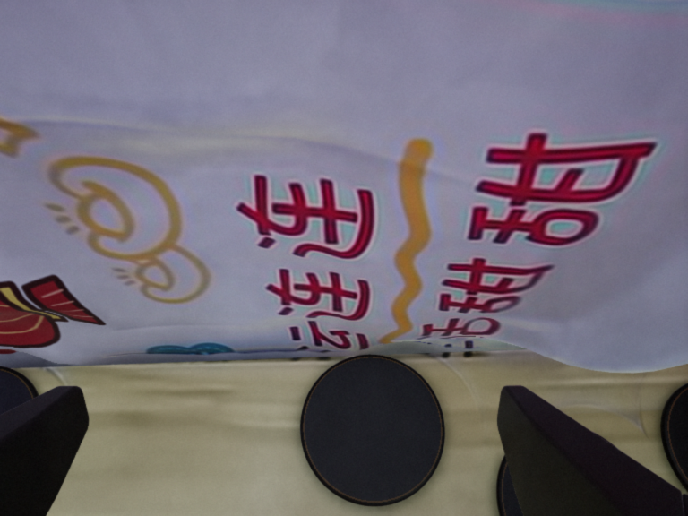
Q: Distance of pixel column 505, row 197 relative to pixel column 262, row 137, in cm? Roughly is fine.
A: 10 cm.
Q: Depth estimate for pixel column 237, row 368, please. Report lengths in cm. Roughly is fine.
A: 38 cm.
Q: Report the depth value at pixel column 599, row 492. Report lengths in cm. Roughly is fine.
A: 6 cm.
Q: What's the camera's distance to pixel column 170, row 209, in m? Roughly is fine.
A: 0.23 m.
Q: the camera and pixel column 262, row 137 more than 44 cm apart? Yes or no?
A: No.
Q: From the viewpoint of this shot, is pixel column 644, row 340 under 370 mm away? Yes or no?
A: Yes.
